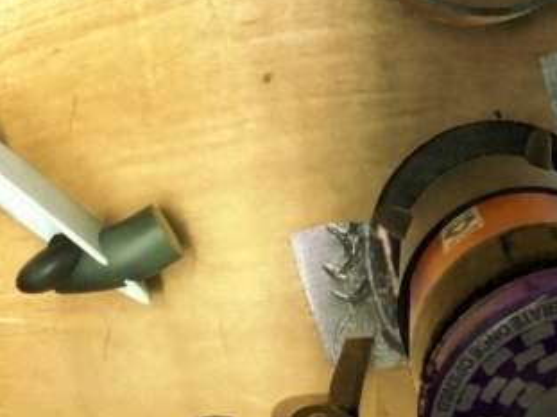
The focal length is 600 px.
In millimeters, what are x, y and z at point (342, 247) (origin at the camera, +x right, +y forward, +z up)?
(27, 249, -16)

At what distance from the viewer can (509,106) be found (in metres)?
0.222

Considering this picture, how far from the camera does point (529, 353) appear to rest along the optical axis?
105mm

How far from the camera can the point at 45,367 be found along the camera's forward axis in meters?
0.299

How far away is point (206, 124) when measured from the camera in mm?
251

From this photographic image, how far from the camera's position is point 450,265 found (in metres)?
0.140

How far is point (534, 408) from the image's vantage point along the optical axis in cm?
10.7

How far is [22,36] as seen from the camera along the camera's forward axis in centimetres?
26.2

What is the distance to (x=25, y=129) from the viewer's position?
27.1cm

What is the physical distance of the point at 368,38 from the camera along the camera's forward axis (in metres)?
0.230

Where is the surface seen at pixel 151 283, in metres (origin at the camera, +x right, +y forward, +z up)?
(-0.059, 0.273, -0.033)
